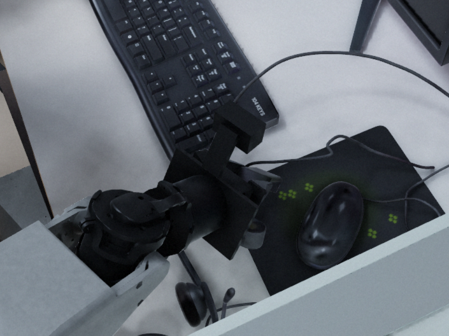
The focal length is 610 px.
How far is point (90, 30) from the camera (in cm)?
89.9
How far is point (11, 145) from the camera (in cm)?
173.0
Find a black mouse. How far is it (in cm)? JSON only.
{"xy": [323, 217], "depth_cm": 66.9}
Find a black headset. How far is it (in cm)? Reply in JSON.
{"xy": [202, 300], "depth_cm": 63.7}
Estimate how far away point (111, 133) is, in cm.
80.3
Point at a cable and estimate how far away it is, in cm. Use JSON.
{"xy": [263, 161], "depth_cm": 68.0}
